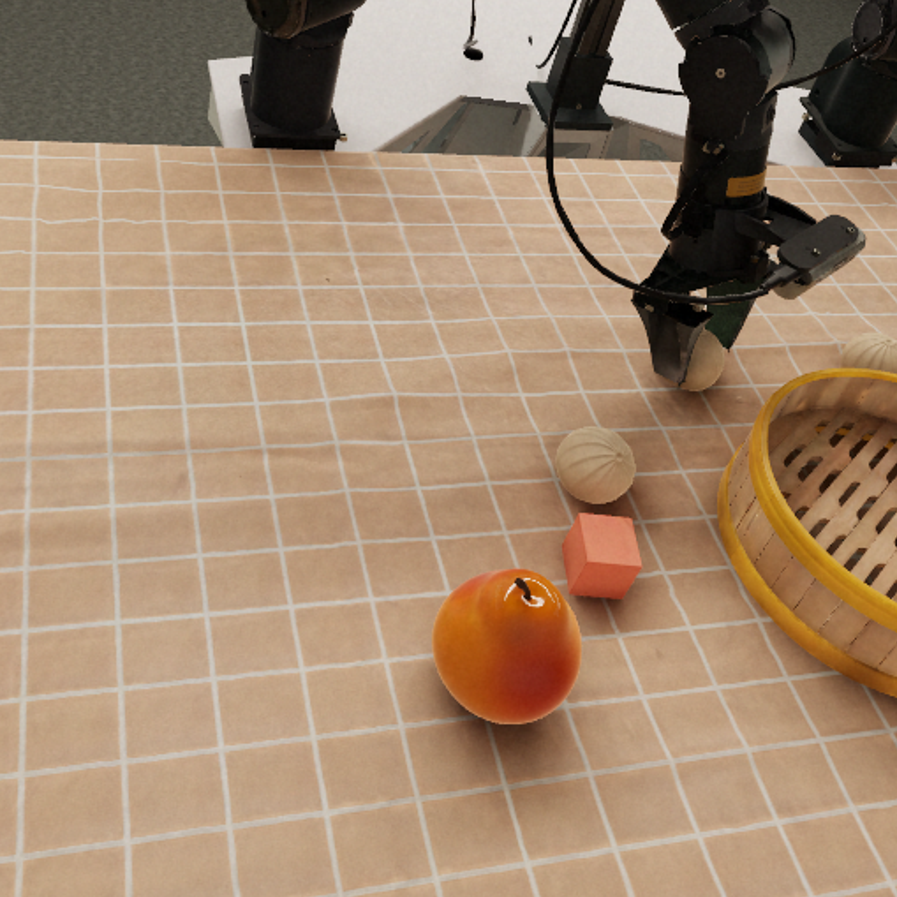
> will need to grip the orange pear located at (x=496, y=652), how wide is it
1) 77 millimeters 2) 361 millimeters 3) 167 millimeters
1
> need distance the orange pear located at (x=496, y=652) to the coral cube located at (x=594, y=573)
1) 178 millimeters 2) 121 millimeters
2
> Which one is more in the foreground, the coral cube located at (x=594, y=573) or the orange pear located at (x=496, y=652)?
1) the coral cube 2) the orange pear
2
